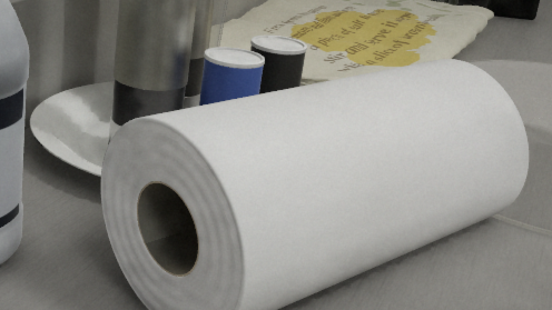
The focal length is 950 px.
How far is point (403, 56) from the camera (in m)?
0.993
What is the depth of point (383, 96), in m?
0.556
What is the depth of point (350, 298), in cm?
53.2
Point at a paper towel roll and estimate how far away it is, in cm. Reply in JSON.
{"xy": [254, 165], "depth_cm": 45.7}
